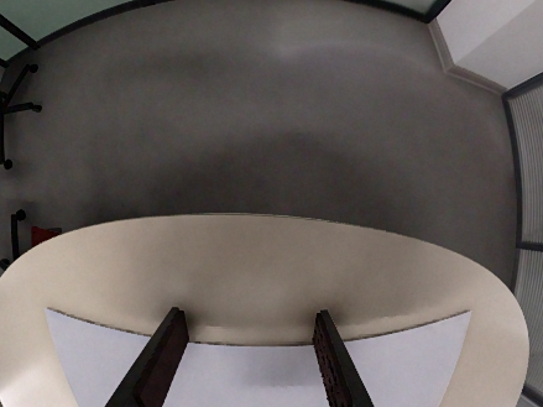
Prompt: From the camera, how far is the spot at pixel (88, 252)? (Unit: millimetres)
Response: 104 mm

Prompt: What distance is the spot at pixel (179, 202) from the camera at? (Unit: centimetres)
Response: 78.3 cm

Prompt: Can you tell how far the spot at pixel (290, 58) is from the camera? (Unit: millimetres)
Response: 812 mm

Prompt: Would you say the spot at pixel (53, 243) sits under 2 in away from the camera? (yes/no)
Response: No

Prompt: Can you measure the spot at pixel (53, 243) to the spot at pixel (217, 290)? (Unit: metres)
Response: 0.110 m

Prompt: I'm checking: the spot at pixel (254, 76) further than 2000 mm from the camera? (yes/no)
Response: No

